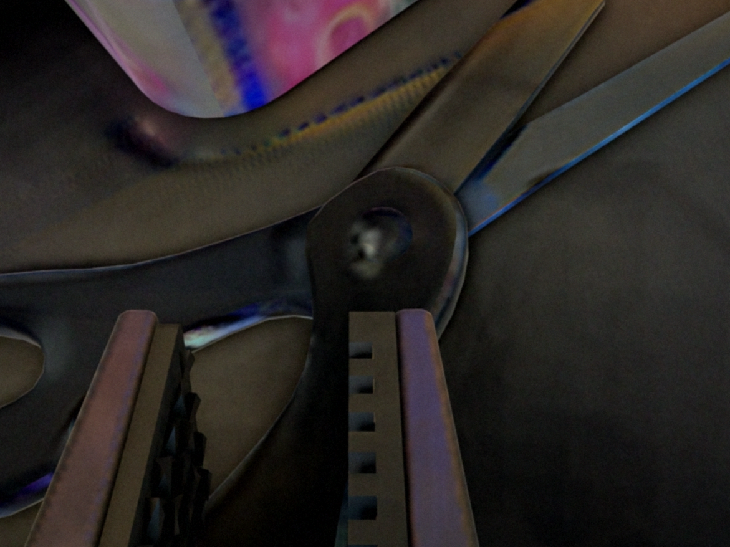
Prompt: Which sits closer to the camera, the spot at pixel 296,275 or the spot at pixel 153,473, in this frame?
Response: the spot at pixel 153,473

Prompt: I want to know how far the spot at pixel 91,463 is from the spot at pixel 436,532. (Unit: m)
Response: about 0.025 metres

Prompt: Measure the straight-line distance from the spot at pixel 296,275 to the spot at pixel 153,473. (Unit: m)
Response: about 0.076 metres

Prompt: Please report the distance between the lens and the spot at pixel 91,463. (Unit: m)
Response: about 0.066 metres

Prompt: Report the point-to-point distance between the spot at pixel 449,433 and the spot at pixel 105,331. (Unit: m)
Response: about 0.088 metres

